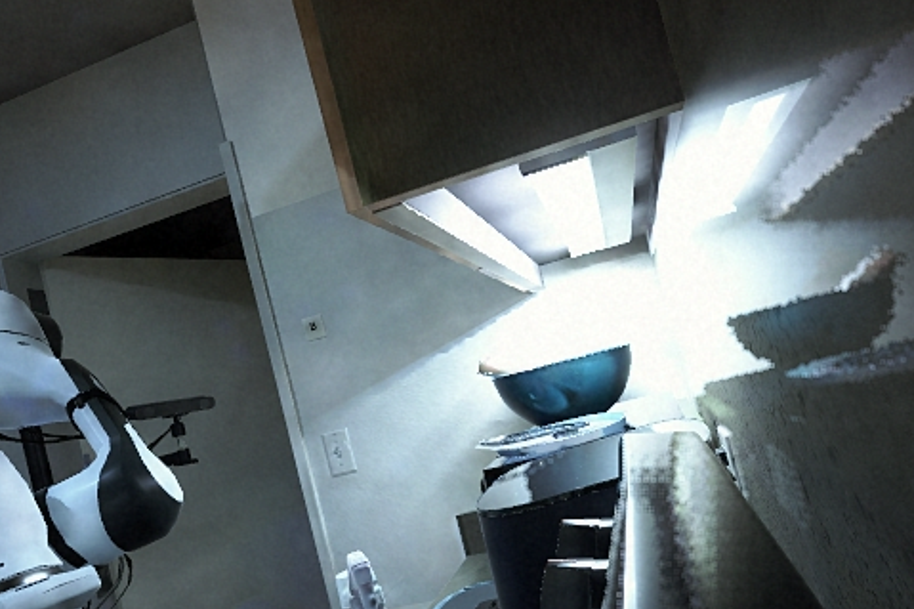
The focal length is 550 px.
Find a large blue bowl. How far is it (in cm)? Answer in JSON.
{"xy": [537, 394], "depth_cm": 101.4}
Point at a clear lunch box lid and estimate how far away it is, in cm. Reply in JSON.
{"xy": [558, 434], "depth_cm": 83.5}
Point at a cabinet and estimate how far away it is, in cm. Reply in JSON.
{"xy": [352, 199], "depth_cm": 49.0}
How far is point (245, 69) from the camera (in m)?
1.470
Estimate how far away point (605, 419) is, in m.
0.977
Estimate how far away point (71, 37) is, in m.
1.553
